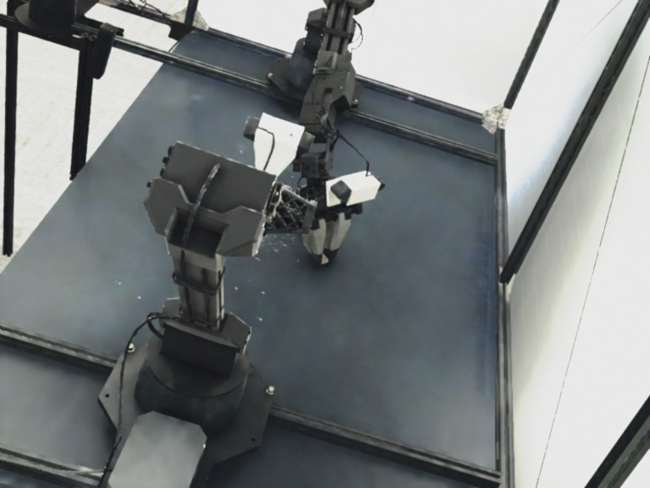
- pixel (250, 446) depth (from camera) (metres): 0.99
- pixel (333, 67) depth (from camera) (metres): 1.32
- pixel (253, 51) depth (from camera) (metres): 1.90
